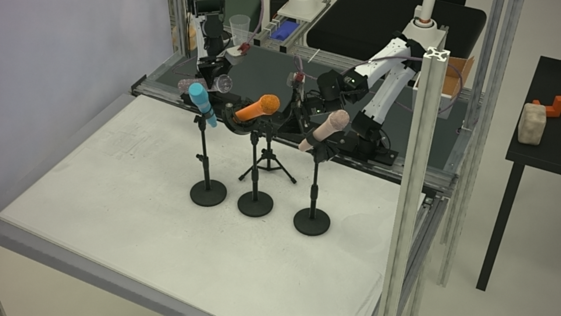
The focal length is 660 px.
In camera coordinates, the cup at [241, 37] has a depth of 9 feet.
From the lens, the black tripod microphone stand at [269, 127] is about 7 feet away.
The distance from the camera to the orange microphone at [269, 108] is 5 feet.
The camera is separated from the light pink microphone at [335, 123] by 5 feet.
